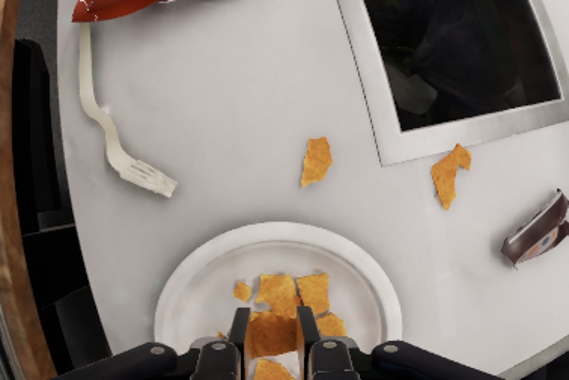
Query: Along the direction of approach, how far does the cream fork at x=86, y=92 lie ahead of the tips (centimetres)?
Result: Around 5.5 centimetres.
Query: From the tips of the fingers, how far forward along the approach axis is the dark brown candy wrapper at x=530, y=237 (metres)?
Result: Around 0.043 metres.
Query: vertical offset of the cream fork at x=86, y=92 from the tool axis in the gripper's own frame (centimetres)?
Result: 12.1 centimetres up.
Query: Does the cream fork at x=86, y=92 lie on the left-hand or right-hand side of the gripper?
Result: Left.
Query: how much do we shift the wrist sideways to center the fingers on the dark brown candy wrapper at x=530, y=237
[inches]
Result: 6.8 inches right.
